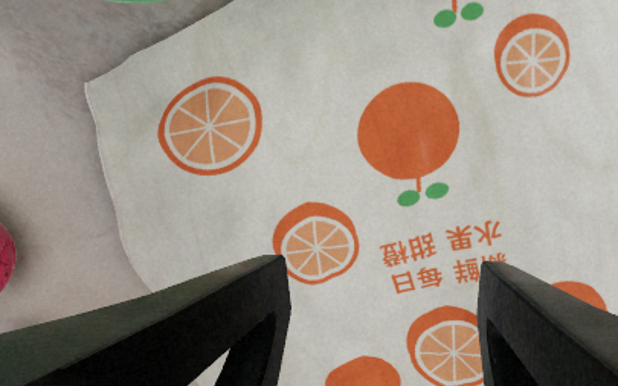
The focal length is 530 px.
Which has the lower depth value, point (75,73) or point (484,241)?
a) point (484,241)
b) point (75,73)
a)
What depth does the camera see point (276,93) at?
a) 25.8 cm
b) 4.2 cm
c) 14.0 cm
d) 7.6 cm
a)
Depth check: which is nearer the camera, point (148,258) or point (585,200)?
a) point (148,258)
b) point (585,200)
b)
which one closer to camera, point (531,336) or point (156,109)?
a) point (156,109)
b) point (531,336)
b)
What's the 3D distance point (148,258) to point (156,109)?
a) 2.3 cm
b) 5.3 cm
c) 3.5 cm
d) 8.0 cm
d)
